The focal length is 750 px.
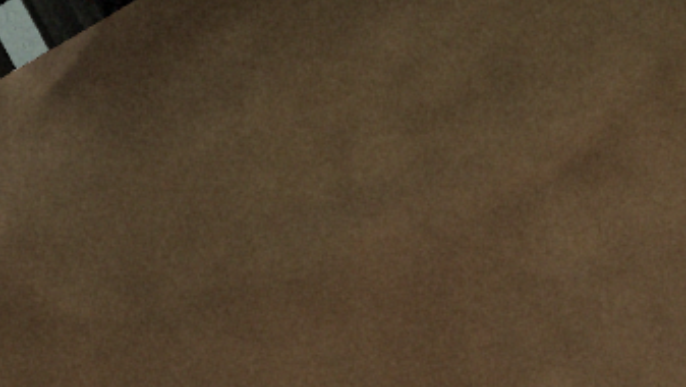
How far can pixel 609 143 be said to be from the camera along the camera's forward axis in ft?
0.43

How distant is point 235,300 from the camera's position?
14.1 centimetres

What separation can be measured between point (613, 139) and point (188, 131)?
7.7cm

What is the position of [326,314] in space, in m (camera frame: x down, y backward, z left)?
(0.022, -0.138, 0.003)

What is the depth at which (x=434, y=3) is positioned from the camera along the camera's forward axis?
0.14 metres

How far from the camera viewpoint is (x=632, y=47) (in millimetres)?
130

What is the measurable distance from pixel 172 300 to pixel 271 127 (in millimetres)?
37

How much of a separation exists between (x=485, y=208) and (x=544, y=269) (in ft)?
0.05

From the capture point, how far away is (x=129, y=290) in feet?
0.47

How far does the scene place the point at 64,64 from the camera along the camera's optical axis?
153 mm

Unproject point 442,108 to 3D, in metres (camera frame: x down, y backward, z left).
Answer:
(-0.015, -0.136, -0.018)

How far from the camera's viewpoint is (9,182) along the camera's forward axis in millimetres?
151

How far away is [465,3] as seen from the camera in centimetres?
13.8

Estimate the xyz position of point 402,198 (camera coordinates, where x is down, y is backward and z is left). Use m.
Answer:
(0.001, -0.136, -0.011)

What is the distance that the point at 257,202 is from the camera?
14.1 centimetres

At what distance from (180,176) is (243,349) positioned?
0.03 metres
